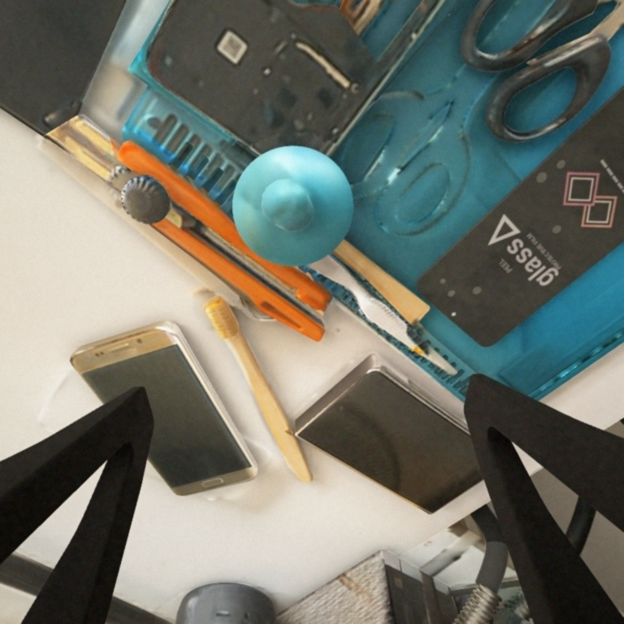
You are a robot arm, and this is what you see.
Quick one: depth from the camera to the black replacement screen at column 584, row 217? About 0.218 m from the camera.
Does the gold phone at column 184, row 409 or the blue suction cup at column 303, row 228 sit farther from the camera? Looks like the gold phone.
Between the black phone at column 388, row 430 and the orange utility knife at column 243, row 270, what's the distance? Around 0.146 m.
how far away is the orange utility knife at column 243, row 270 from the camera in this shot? About 0.221 m from the camera.
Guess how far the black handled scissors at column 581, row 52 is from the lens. Around 0.175 m.
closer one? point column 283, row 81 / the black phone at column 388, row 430 The closer one is point column 283, row 81.
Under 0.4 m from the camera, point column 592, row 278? yes
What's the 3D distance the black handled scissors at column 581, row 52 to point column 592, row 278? It's about 0.121 m.
